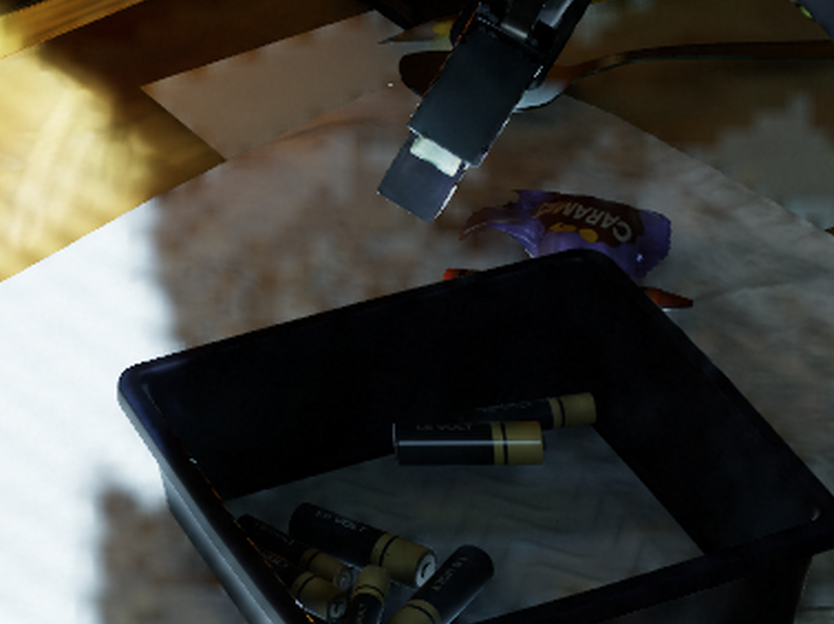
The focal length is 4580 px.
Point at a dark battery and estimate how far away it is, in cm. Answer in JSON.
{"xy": [519, 435], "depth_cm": 145.2}
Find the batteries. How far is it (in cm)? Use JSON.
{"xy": [471, 561], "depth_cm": 139.4}
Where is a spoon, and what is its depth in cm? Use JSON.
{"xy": [537, 98], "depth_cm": 165.6}
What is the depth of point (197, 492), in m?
1.362
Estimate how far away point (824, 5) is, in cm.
142.4
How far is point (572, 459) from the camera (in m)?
1.463
